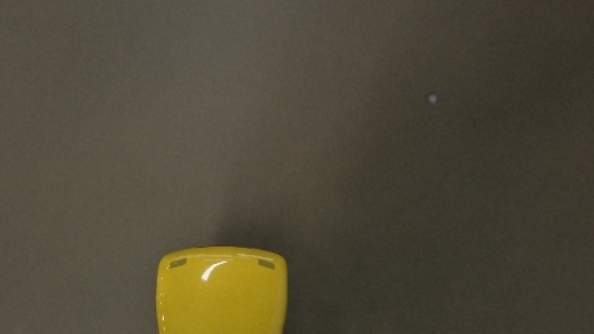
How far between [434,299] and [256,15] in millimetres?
183

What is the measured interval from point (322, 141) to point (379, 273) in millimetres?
75

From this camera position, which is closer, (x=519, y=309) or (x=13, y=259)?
(x=13, y=259)

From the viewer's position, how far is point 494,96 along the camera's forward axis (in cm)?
20.2

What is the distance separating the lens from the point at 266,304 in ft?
0.334

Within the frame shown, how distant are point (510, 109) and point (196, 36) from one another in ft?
0.591

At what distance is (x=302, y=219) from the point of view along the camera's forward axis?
169 millimetres

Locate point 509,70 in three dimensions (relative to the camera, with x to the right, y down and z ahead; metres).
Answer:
(0.114, -0.051, 0.208)

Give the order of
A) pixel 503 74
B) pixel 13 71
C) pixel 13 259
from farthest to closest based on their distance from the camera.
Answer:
pixel 503 74, pixel 13 71, pixel 13 259

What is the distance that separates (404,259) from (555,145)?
0.104 meters

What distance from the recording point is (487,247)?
0.592 feet

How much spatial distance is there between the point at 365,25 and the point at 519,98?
0.307ft

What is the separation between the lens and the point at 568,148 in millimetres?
201

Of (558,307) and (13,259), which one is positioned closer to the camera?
(13,259)

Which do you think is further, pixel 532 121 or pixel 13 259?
pixel 532 121

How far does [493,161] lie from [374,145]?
0.063 m

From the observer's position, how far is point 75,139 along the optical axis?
159 mm

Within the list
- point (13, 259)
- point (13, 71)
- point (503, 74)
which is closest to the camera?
point (13, 259)

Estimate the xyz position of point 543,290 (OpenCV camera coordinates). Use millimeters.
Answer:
(120, 65, 179)

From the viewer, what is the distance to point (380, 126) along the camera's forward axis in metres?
0.188

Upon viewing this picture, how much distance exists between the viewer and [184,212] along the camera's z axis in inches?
6.28

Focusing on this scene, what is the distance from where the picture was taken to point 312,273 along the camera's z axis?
16.3cm

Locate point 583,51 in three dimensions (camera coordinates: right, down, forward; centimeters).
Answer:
(15.5, -6.2, 21.7)
